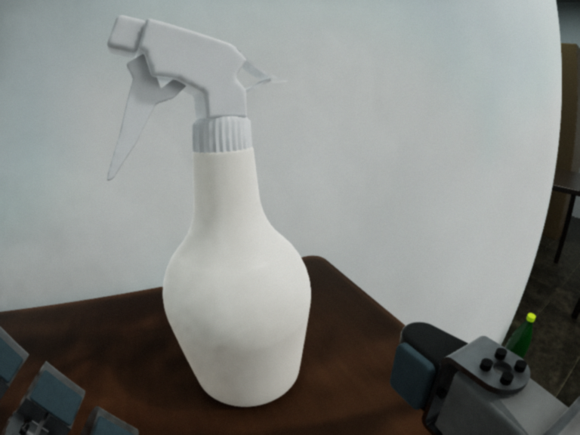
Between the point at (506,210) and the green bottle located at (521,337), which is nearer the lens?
The point at (506,210)

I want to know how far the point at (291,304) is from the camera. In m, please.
0.147 metres

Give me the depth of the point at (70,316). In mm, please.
239 millimetres

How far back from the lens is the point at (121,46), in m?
0.100 metres

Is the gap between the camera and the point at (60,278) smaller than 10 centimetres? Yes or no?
No

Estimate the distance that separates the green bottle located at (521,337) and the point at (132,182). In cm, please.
129.8 centimetres

